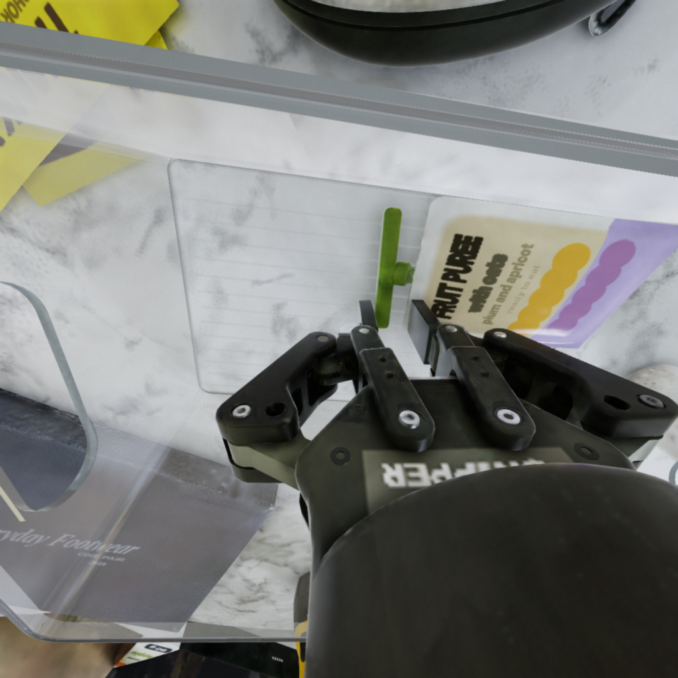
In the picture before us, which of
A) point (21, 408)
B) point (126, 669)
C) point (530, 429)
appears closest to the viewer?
point (530, 429)

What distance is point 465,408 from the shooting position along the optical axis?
8.3cm

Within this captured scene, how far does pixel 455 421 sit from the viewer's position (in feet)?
0.258

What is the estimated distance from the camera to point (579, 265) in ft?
0.439

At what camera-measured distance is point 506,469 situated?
39 mm

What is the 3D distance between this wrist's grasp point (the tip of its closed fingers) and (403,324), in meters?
0.011

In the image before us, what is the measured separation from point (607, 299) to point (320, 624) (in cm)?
18.3

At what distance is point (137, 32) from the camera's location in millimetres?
113

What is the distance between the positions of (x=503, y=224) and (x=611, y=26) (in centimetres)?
8.5

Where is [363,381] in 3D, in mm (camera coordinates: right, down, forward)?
(9, 15, 102)

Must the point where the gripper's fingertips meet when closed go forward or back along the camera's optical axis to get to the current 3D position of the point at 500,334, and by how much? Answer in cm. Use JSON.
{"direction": "back", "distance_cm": 5.2}

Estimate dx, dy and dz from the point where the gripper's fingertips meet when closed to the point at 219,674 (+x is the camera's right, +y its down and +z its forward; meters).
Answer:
(-0.282, 0.721, 0.421)

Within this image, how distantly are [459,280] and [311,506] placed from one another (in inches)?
5.19

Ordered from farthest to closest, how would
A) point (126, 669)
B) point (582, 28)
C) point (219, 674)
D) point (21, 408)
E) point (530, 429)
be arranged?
point (219, 674) > point (126, 669) > point (21, 408) > point (582, 28) > point (530, 429)

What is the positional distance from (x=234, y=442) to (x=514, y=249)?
0.476 ft

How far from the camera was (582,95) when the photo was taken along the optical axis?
13.1 cm

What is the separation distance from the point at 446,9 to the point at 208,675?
97.6cm

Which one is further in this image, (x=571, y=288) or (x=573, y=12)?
(x=571, y=288)

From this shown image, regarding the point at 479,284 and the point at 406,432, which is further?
the point at 479,284

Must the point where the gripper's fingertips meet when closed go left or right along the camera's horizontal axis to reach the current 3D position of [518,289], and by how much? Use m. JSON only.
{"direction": "right", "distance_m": 0.062}

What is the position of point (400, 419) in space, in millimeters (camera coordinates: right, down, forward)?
(16, 20, 70)

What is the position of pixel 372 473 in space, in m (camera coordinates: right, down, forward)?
(0.008, 0.031, 0.065)

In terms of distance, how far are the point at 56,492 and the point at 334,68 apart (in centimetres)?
33.4

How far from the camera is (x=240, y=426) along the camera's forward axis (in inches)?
3.01

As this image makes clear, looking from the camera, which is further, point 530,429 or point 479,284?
point 479,284

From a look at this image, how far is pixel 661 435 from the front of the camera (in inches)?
3.18

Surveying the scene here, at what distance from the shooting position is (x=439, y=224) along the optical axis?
13.4cm
